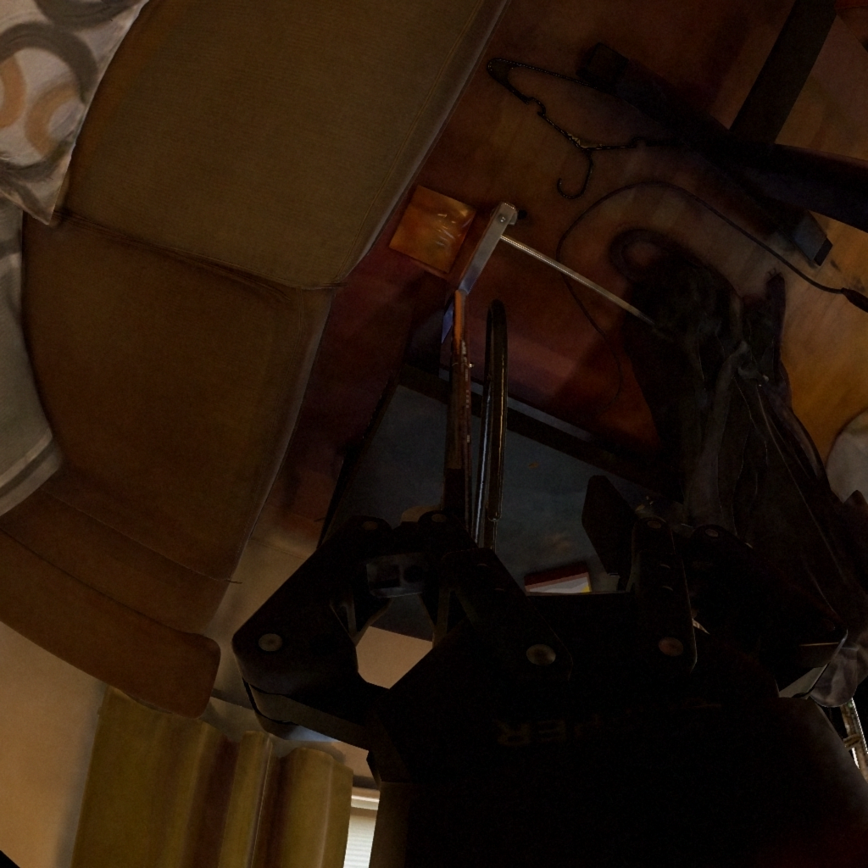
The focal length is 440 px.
<question>Up or down relative to the camera picture to get the arm pointing at the black coat hanger at (x=497, y=309)? Answer in a sentence.</question>
<answer>Go up to aim at the black coat hanger at (x=497, y=309).</answer>
<question>Up or down relative to the camera picture to get the arm pointing at pixel (x=325, y=110)? Answer in a sentence.</question>
<answer>Go up to aim at pixel (x=325, y=110).</answer>
<question>Up or down relative to the camera picture to get the arm pointing at pixel (x=375, y=229)? Answer in a sentence.</question>
<answer>Go up to aim at pixel (x=375, y=229).</answer>
<question>Which way, and how far, should the hand shift sideways to be centered on pixel (x=325, y=110) (inches)? A rough figure will do. Tell me briefly.</question>
<answer>Close to 6 inches to the left.</answer>
<question>Is the metallic clothes rack at (x=461, y=403) beyond where the jaws end up after a 20 inches advance along their pointing direction?</question>
<answer>nope</answer>
<question>By how much, and which way, is pixel (x=375, y=229) off to the side of the gripper (inches)? A rough figure will do. Tell me briefly.</question>
<answer>About 4 inches to the left, I think.</answer>
